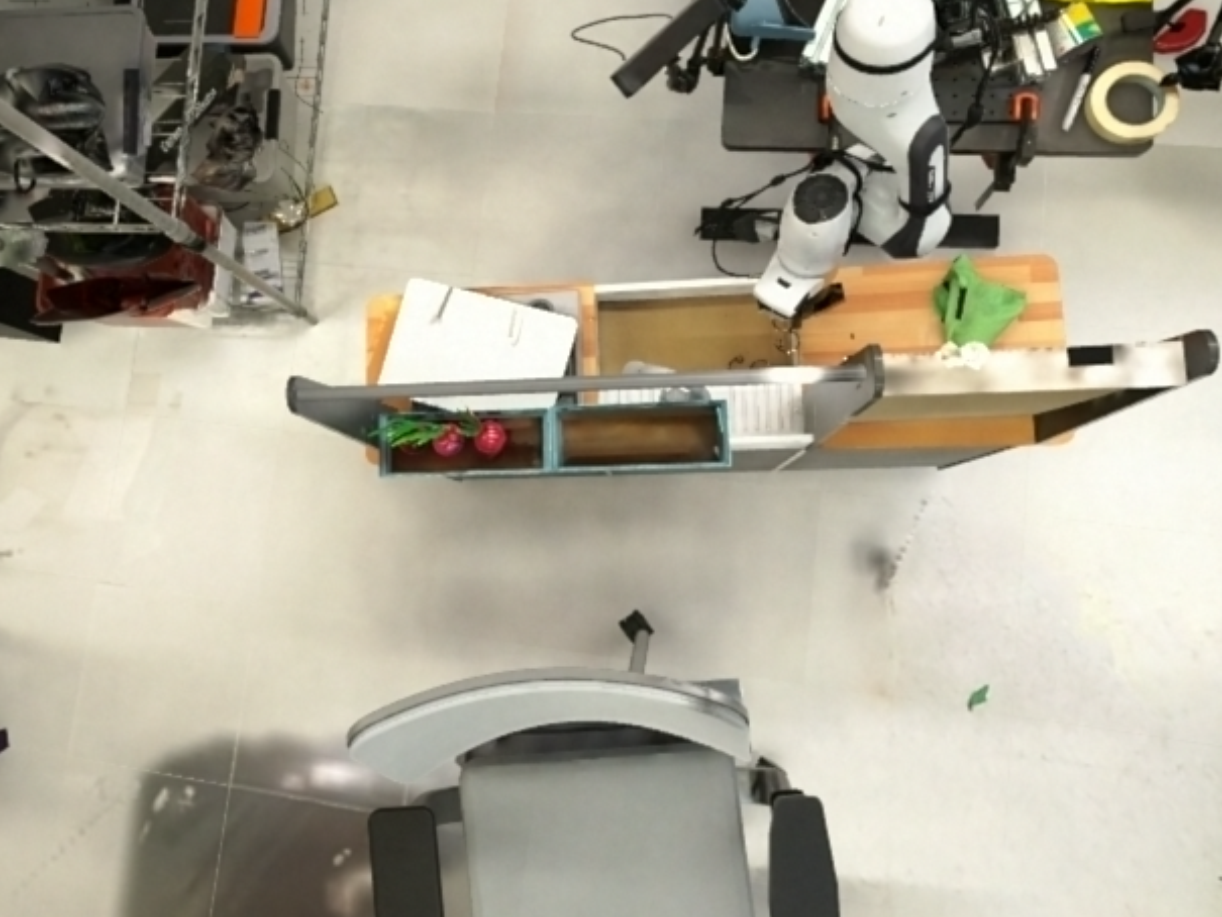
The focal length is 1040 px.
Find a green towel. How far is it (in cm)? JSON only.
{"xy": [986, 310], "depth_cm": 161.2}
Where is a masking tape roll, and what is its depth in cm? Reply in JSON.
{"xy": [1097, 116], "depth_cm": 147.4}
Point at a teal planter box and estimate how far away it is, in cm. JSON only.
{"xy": [659, 423], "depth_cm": 159.3}
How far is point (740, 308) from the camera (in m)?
1.78
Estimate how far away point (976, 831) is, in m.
2.05
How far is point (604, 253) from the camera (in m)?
2.34
